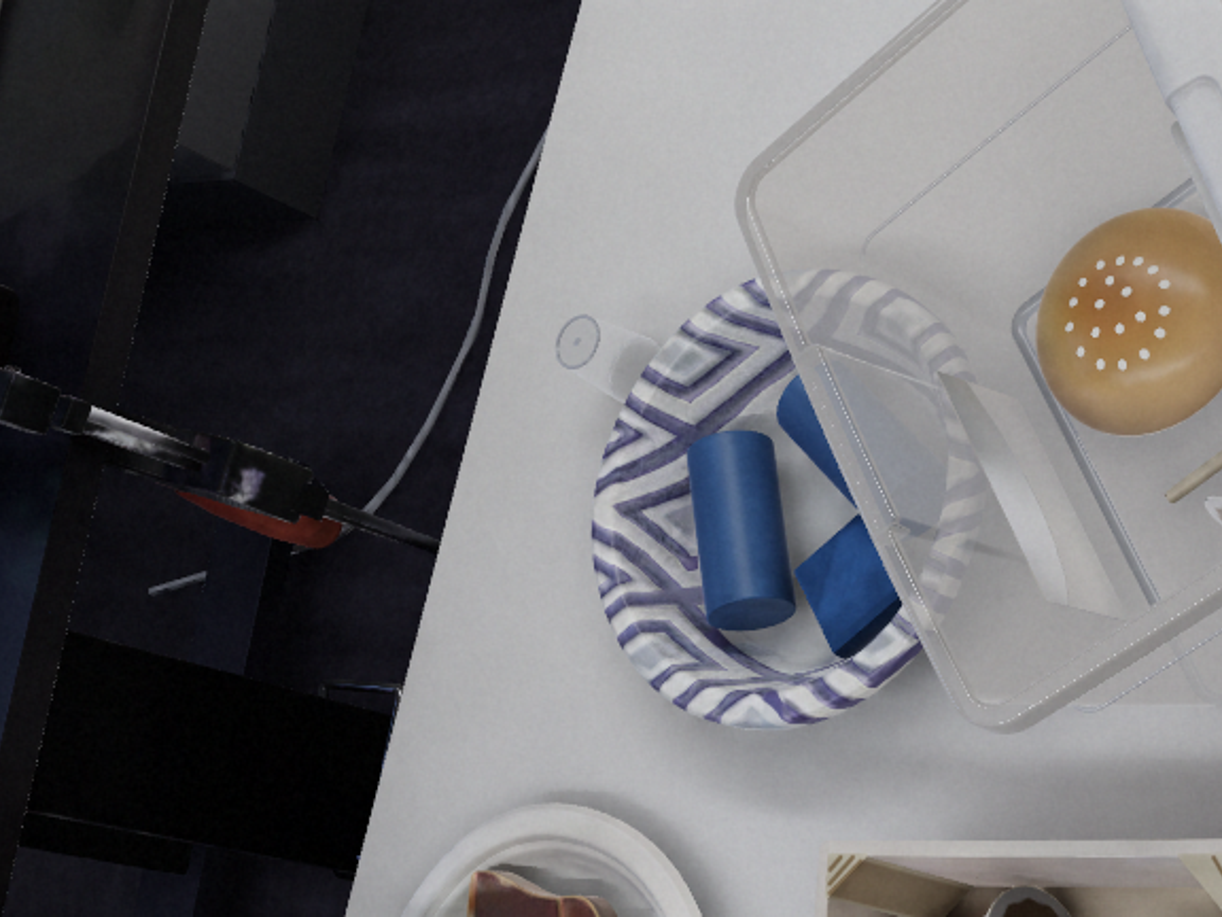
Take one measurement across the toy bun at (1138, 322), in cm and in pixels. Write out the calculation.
Actual span ≈ 6.8 cm
Opposite edges: (1095, 227), (1183, 422)
Apparent span = √((1183 − 1095)² + (422 − 227)²) = 214 px
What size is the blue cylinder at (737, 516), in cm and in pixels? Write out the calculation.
Actual span ≈ 6.6 cm
Opposite edges: (726, 431), (753, 630)
Apparent span = √((753 − 726)² + (630 − 431)²) = 201 px
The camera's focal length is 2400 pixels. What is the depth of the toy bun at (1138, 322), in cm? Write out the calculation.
Distance = focal length × actual span ÷ apparent span = 2400 × 6.8 ÷ 214 = 76.3 cm
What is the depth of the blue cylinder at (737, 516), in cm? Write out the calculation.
Distance = focal length × actual span ÷ apparent span = 2400 × 6.6 ÷ 201 = 78.8 cm
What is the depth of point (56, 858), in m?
2.174
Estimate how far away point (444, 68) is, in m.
2.154
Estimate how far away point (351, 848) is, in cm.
102.2
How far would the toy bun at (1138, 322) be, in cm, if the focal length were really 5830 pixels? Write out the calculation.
Distance = focal length × actual span ÷ apparent span = 5830 × 6.8 ÷ 214 = 185.3 cm
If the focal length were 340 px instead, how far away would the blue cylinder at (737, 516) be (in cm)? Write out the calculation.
Distance = focal length × actual span ÷ apparent span = 340 × 6.6 ÷ 201 = 11.2 cm
